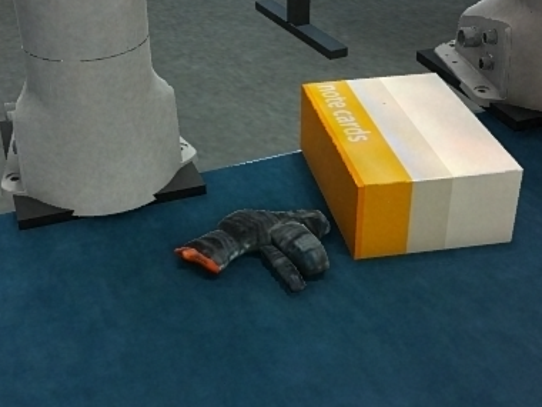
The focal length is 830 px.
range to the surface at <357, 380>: 566 millimetres.
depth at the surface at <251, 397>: 552 millimetres.
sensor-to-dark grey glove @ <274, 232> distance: 673 millimetres.
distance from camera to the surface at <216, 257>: 654 millimetres.
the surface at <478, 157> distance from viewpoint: 678 millimetres.
